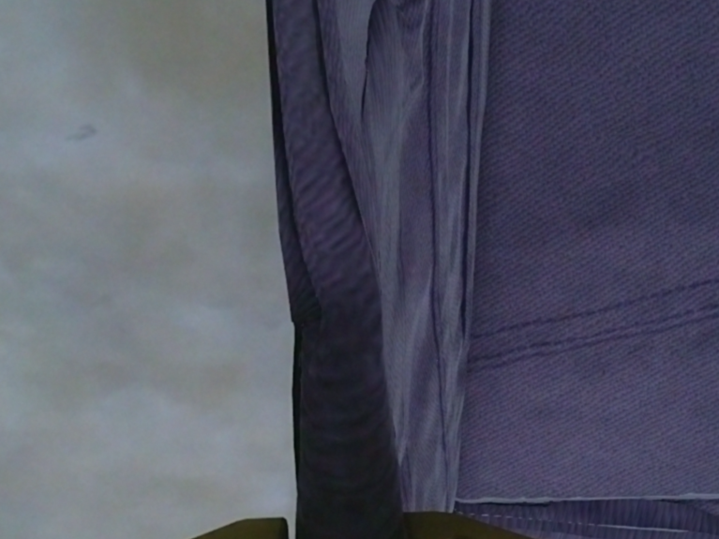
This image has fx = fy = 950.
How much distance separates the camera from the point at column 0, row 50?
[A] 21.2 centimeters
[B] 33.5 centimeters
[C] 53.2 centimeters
A
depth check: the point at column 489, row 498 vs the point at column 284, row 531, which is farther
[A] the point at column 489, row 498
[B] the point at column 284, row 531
A
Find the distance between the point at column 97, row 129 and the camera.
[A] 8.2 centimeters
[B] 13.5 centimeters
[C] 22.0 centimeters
C
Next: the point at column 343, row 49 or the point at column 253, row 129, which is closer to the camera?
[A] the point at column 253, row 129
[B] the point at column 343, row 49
B
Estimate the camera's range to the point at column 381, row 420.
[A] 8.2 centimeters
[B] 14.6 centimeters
A
